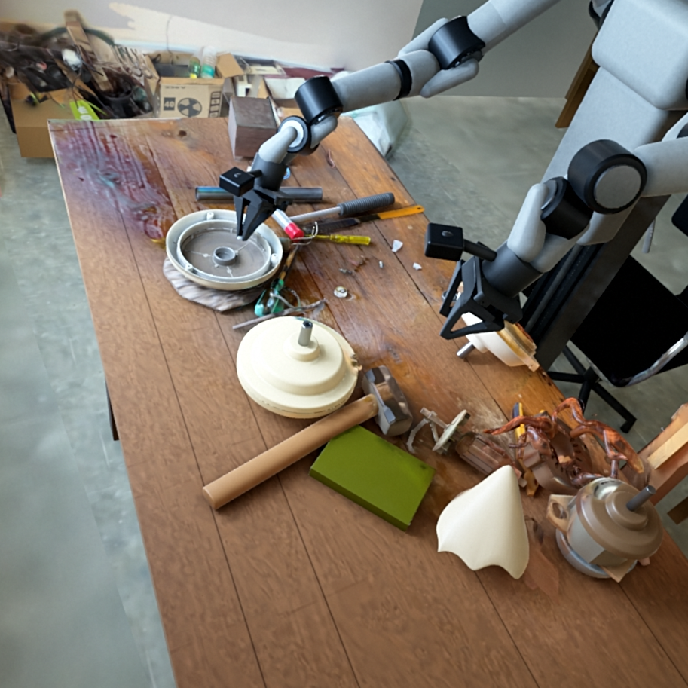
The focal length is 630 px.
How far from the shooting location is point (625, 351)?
5.728ft

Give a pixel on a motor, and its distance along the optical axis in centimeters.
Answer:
(589, 520), 79.8 centimeters

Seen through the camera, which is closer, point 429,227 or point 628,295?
point 429,227

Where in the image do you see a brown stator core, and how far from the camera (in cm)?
[543, 471], 88.5 cm

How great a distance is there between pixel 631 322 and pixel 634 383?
22.4 centimetres

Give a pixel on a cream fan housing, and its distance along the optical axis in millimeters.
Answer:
[295,381], 875 millimeters

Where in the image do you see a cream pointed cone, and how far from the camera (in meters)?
[497,506], 0.796 meters

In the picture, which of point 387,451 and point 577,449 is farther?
point 577,449

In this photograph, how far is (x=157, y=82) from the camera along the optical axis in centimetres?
274.4

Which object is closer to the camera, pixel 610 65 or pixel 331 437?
pixel 331 437

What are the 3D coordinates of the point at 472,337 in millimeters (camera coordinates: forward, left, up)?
(1049, -212, 10)

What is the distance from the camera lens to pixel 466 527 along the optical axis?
2.592ft

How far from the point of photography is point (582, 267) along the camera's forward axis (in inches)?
53.57

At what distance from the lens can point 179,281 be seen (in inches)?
41.18

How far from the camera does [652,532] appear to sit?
79.8 cm

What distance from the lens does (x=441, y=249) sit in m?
0.71

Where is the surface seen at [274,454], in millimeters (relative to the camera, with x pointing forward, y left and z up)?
(838, 93, -150)

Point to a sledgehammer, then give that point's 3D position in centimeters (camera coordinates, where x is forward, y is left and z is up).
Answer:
[236,483], at (80.0, 13.9, -18.0)

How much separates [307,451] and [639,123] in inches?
30.17

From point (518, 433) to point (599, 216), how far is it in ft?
1.53

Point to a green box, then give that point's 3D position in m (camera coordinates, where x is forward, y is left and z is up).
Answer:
(354, 466), at (0.861, -0.014, -0.169)

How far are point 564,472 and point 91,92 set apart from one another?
2.46 m

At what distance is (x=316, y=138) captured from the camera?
1.01 metres
